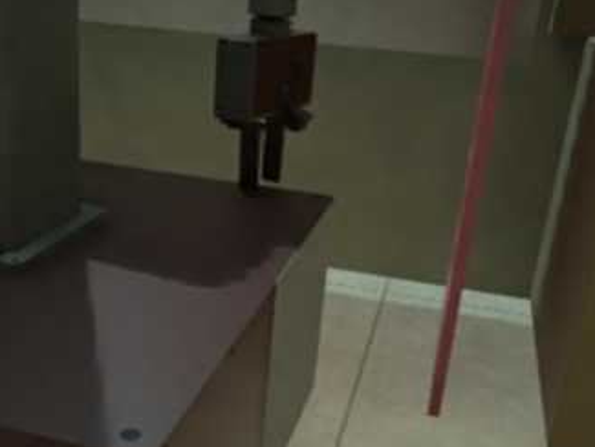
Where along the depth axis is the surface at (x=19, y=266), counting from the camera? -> 67.5 cm
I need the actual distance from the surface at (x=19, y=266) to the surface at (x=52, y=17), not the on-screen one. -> 21.5 cm
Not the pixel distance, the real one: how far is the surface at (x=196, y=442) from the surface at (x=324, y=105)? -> 109.0 cm
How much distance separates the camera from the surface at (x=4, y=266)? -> 67.3 cm
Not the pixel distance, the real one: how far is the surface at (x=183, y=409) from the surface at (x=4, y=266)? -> 25.5 cm
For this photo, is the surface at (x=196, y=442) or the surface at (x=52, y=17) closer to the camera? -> the surface at (x=196, y=442)
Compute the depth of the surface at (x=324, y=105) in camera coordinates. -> 156.1 cm
